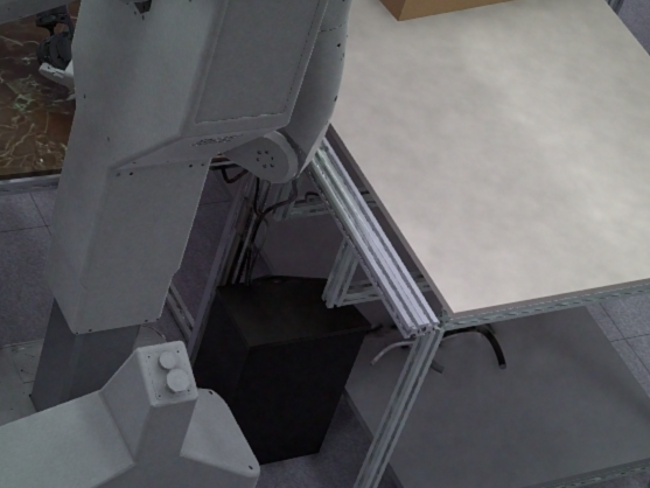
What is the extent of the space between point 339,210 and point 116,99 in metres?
0.611

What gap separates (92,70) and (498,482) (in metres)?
1.321

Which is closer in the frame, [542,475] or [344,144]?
[344,144]

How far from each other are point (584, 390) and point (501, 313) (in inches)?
31.60

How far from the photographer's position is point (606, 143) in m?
3.923

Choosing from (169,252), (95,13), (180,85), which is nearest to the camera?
(180,85)

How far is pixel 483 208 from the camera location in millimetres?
3684

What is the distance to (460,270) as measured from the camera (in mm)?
3545

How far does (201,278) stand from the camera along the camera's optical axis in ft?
14.545

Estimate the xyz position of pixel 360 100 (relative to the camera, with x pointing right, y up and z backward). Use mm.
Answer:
(66, 269, -3817)

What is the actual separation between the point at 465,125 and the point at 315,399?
623 millimetres

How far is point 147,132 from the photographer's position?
3.039m

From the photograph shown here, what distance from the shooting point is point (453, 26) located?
4.071 meters

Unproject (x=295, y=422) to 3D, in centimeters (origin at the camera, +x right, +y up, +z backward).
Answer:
(-5.8, -35.4, -402.8)

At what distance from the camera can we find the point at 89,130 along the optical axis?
10.617 feet

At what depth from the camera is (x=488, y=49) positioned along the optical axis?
159.24 inches

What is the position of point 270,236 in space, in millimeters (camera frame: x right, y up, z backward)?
(-118, 16, -4363)

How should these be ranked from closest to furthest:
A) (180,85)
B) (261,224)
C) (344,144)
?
1. (180,85)
2. (344,144)
3. (261,224)

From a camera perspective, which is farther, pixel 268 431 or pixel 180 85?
pixel 268 431

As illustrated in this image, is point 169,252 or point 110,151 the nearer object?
point 110,151

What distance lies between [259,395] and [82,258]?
68.4 centimetres

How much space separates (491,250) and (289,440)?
0.704m

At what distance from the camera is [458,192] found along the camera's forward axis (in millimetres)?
3698
